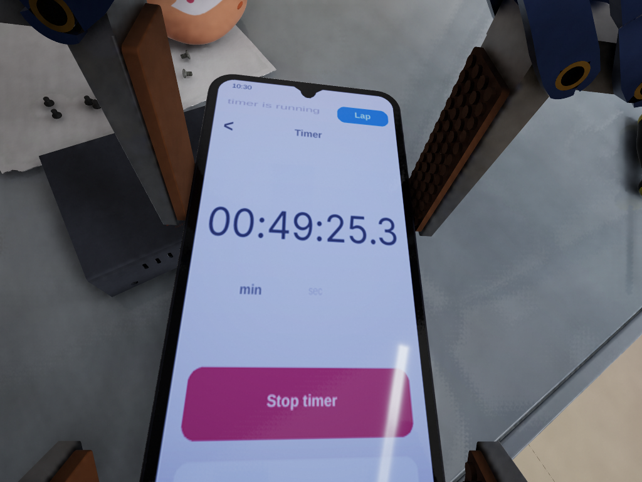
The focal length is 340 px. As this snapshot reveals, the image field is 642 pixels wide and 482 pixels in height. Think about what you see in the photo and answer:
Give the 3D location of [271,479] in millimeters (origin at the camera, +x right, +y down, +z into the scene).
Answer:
(-12, 57, 81)

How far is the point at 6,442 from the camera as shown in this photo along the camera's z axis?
0.450 feet

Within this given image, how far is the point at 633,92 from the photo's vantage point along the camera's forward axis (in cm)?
7.0

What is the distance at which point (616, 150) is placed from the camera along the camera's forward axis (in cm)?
26.7

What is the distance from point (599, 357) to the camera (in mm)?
194

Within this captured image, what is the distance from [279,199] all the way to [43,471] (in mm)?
83

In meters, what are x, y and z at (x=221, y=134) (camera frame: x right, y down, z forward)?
(-0.034, -0.037, 0.117)

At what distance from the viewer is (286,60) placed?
0.25 metres

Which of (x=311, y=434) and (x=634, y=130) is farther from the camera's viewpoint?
(x=634, y=130)

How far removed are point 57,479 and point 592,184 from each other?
31.9 centimetres

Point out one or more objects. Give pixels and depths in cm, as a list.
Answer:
- phone [274,302]: 9.7 cm

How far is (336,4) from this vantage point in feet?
0.94

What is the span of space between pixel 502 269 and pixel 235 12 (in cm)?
24.3

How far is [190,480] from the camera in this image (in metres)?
0.08

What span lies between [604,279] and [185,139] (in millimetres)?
254

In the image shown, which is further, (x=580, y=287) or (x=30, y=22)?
(x=580, y=287)

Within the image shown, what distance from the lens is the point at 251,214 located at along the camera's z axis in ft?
0.35

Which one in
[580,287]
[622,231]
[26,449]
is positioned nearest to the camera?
[26,449]
